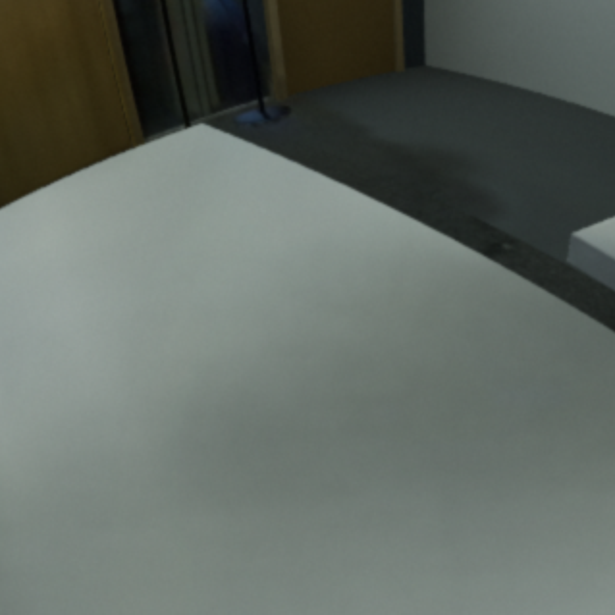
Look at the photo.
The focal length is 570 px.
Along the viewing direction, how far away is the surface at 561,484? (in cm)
23.2 centimetres
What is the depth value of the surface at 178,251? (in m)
0.474 metres
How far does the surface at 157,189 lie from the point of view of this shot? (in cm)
60.7 centimetres
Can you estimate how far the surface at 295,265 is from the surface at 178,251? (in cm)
11.3 centimetres
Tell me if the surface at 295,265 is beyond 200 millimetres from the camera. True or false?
True
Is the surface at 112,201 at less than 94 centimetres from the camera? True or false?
True
